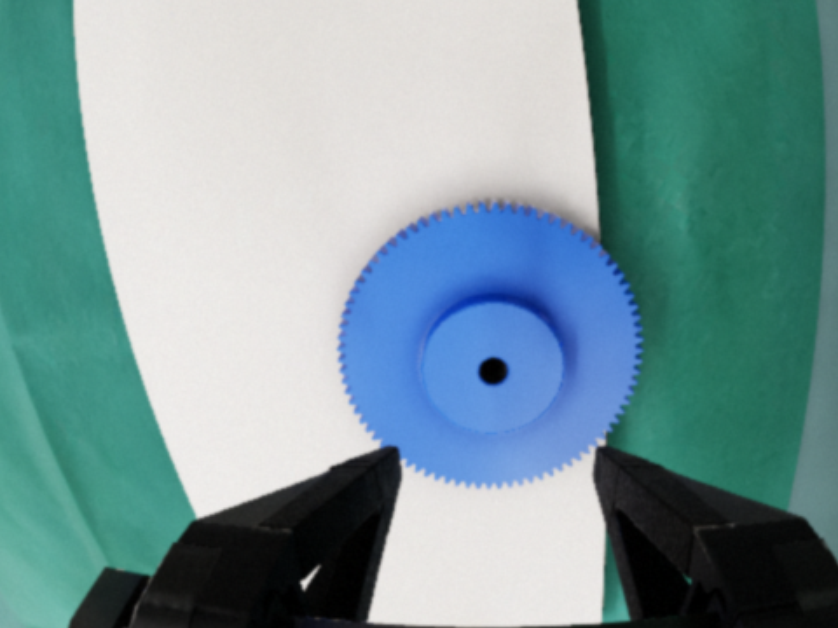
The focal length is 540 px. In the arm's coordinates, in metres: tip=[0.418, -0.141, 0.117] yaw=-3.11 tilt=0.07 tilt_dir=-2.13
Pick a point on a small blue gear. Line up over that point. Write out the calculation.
Small blue gear: at (467, 344)
Where the gripper would land: (486, 393)
Offset right in the image ~ -0.007 m
Offset up in the image ~ 0.020 m
Image right, in the arm's axes = (cos(yaw), sin(yaw)) = (cos(-3.11), sin(-3.11)) = (-1.000, -0.032)
Image up, in the arm's axes = (-sin(yaw), cos(yaw)) = (0.032, -1.000)
Move = offset right * image right + offset up * image up = -0.007 * (-1.000, -0.032) + 0.020 * (0.032, -1.000) = (0.008, -0.020) m
Target = tip + move = (0.418, -0.141) + (0.008, -0.020) = (0.426, -0.161) m
Distance to move = sqrt(0.008**2 + (-0.020)**2) = 0.022 m
Lined up already (within 0.02 m)? 0.022 >= 0.02, so no
